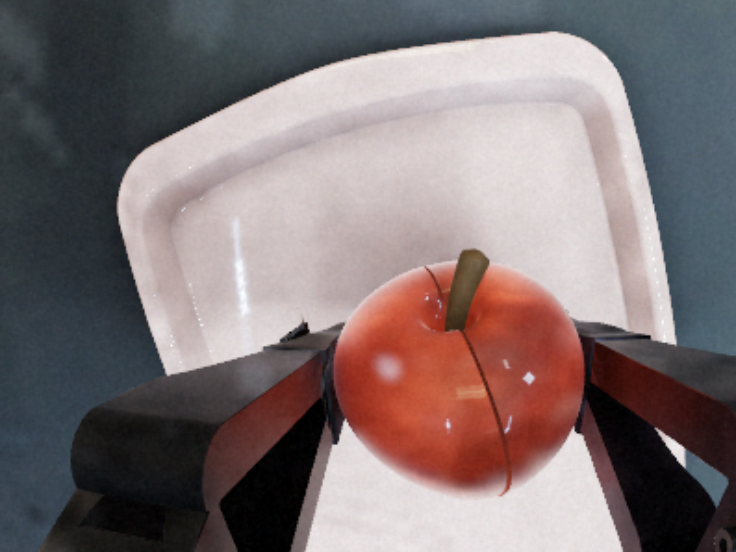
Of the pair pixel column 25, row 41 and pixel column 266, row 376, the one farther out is pixel column 25, row 41.
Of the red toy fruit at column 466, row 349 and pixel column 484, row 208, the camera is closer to the red toy fruit at column 466, row 349.
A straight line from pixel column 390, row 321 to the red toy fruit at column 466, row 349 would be 0.6 inches long.
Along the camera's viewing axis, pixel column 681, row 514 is 3.2 inches out.
